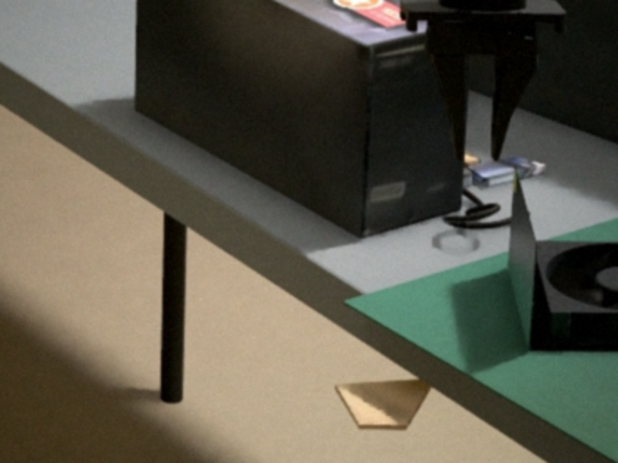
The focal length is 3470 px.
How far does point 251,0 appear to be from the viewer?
8.681 feet

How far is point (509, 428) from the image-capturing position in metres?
2.403

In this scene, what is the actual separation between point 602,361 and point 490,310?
108mm

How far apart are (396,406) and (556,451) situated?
5.52 inches

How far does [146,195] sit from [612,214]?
372 millimetres

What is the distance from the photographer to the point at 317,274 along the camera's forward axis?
2566mm

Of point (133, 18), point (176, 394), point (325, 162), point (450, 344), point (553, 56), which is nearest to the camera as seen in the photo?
point (450, 344)

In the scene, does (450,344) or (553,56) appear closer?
(450,344)

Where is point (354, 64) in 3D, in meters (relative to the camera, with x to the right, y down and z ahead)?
(0.034, -0.124, 2.558)

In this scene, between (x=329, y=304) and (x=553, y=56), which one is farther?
(x=553, y=56)

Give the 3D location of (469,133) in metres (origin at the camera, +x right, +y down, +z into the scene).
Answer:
(0.130, -0.079, 2.801)

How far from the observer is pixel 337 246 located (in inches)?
102.06

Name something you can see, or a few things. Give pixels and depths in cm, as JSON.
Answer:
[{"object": "tan cardboard sheet", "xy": [394, 412], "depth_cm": 244.1}, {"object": "dark cable", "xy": [457, 221], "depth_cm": 259.4}, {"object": "black computer component", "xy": [550, 291], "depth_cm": 246.7}]

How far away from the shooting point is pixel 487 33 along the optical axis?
2.220 metres

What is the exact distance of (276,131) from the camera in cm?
265.9

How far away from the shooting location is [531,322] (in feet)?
7.964

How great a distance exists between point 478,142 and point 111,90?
12.24 inches

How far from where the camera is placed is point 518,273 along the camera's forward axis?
249.9 cm
